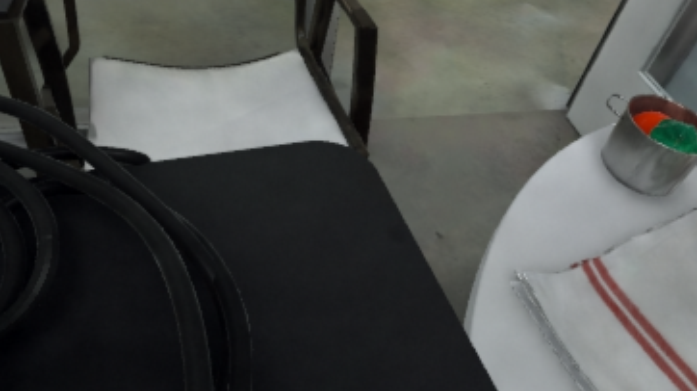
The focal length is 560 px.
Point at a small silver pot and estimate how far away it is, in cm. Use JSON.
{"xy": [659, 178], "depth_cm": 56.6}
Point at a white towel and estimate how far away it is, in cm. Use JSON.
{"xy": [657, 366], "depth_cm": 43.1}
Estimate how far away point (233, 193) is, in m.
0.225
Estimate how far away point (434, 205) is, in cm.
147.7
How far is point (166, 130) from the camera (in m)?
0.937
